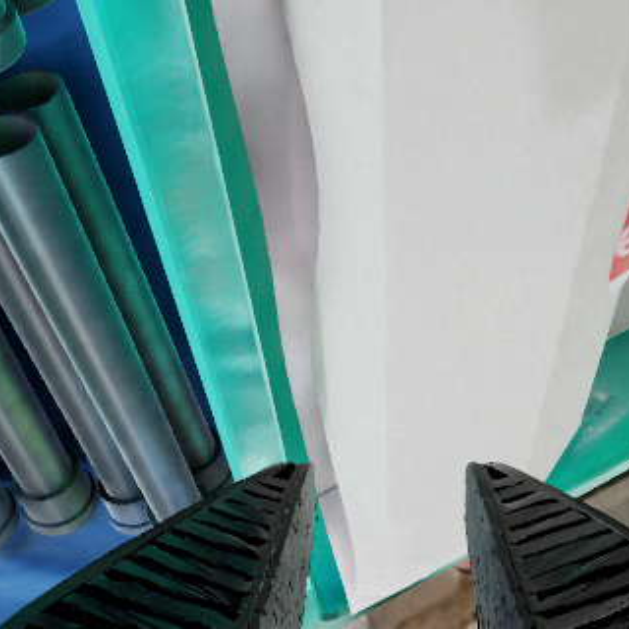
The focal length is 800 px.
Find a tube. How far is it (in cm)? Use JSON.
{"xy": [91, 344], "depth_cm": 29.3}
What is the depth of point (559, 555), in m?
0.09
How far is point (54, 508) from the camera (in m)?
0.37
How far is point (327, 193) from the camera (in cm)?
16.2
